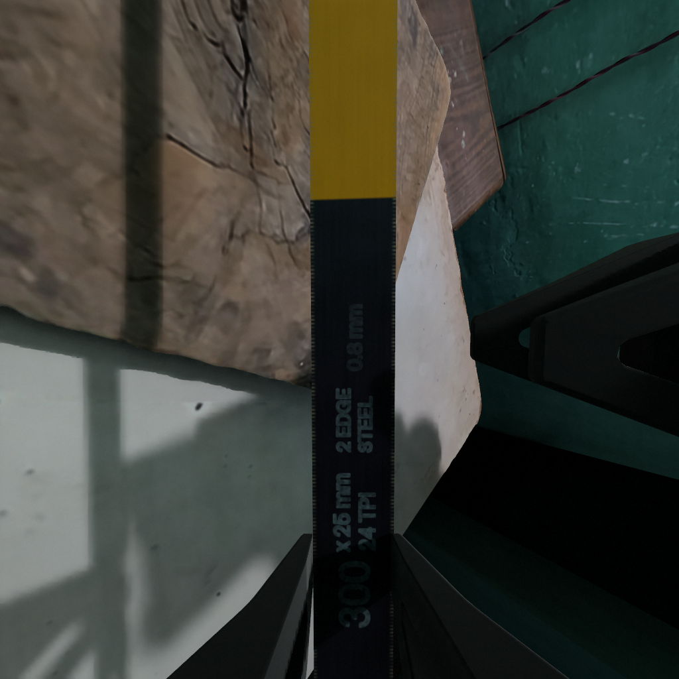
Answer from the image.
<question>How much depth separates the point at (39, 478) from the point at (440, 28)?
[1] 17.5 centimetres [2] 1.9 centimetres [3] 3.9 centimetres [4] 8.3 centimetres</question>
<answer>[1]</answer>
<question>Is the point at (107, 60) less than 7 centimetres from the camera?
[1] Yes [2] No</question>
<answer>[2]</answer>
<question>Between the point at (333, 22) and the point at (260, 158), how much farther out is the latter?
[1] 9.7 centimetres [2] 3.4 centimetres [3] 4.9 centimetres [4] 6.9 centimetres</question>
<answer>[4]</answer>
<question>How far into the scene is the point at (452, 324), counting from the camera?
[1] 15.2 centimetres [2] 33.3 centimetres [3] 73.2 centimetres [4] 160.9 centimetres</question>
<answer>[2]</answer>
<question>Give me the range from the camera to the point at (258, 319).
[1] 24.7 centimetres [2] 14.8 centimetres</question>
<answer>[2]</answer>
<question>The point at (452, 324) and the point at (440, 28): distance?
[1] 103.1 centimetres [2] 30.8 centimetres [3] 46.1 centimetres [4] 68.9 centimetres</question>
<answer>[2]</answer>
